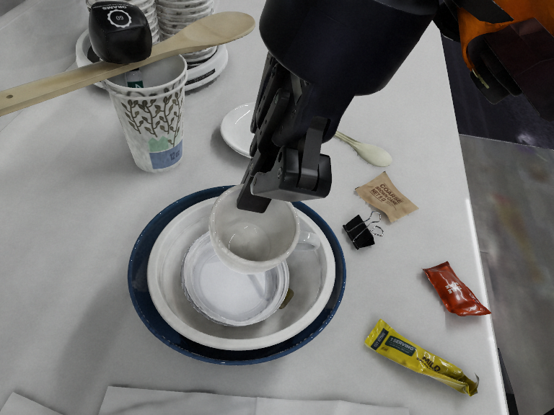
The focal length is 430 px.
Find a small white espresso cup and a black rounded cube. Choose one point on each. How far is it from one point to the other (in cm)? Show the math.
Small white espresso cup: at (245, 251), depth ≈ 32.7 cm
Black rounded cube: at (113, 27), depth ≈ 38.8 cm
Gap across the image ≈ 23.3 cm
Depth gap = 38.8 - 32.7 = 6.1 cm
Distance = √(gap across the image² + depth gap²) = √(23.3² + 6.1²) = 24.1 cm
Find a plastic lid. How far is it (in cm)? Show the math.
Pixel: (216, 292)
Edge pixels: (184, 265), (282, 301)
Apparent span = √((282 - 184)² + (301 - 265)²) = 104 px
True span ≈ 9.0 cm
Depth = focal length · true span / apparent span = 430 · 9.0 / 104 = 37.2 cm
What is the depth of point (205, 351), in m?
0.362
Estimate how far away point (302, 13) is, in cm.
18.6
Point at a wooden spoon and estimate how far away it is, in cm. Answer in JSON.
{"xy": [216, 29], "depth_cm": 49.6}
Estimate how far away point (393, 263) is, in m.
0.443
